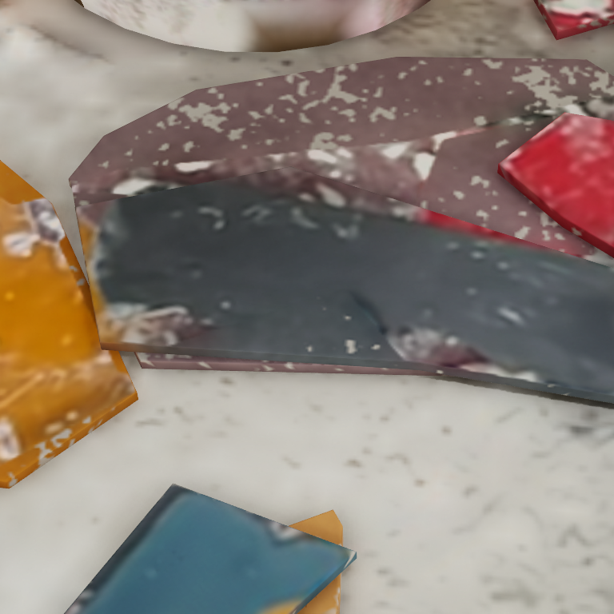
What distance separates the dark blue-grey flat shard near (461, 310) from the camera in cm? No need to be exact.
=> 47
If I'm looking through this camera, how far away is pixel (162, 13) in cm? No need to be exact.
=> 53
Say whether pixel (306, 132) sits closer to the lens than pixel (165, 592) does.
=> No.
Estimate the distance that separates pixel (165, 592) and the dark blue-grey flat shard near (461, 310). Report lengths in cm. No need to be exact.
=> 11
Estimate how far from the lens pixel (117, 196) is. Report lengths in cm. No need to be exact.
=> 50
